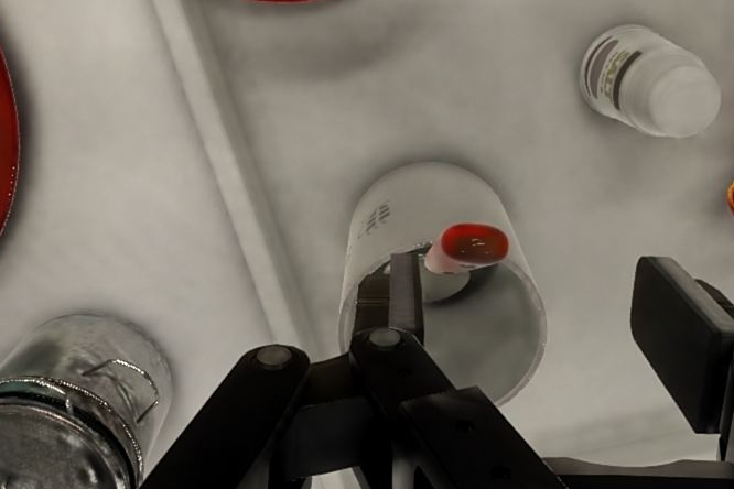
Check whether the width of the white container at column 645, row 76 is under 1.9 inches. Yes.
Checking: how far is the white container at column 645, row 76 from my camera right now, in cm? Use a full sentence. Along the camera's viewing axis, the white container at column 645, row 76 is 27.6 centimetres out.
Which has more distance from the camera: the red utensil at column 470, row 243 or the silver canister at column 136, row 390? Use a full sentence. Comparing the red utensil at column 470, row 243 and the silver canister at column 136, row 390, the more distant object is the silver canister.
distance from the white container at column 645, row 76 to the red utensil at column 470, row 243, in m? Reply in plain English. Straight-line distance, the white container at column 645, row 76 to the red utensil at column 470, row 243: 0.138 metres.
